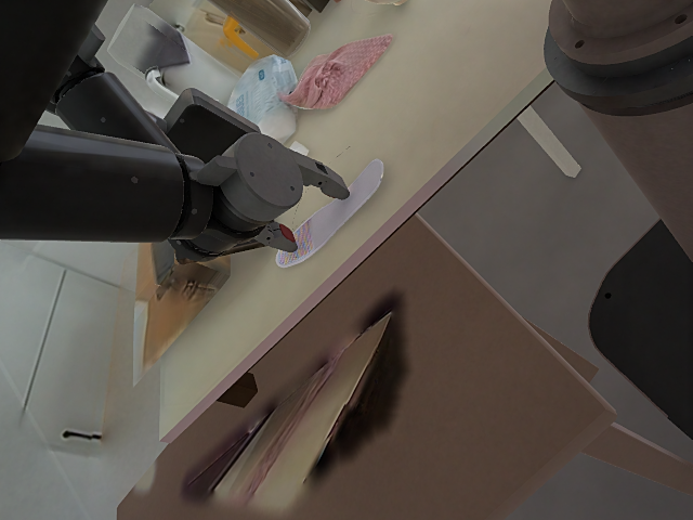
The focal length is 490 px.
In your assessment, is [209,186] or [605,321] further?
[605,321]

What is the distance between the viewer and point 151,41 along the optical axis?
1.072 m

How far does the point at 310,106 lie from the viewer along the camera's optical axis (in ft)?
3.118

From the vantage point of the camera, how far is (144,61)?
3.571 feet

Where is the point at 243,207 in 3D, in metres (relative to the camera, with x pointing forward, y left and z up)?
(0.413, 0.088, 0.045)

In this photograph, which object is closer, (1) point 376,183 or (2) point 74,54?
(2) point 74,54

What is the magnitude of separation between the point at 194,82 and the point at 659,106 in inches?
41.07

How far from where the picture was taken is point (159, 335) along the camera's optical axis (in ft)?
3.121

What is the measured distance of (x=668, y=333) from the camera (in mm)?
807

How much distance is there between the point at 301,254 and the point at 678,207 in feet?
1.632

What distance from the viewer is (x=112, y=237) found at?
369 mm

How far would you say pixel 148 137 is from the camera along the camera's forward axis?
0.457m

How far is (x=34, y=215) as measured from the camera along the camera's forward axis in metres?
0.315

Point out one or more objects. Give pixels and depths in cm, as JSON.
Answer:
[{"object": "beige furniture", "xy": [546, 137], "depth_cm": 122.8}, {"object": "white insole", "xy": [322, 229], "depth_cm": 75.7}, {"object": "pink crumpled cloth", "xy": [331, 74], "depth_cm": 90.6}, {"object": "translucent brown utensil jar", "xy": [274, 17], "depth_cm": 108.7}]

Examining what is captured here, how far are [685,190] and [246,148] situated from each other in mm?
369

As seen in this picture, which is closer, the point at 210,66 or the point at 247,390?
the point at 247,390

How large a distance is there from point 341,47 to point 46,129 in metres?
0.752

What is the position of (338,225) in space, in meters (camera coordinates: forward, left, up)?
(0.726, 0.012, 0.051)
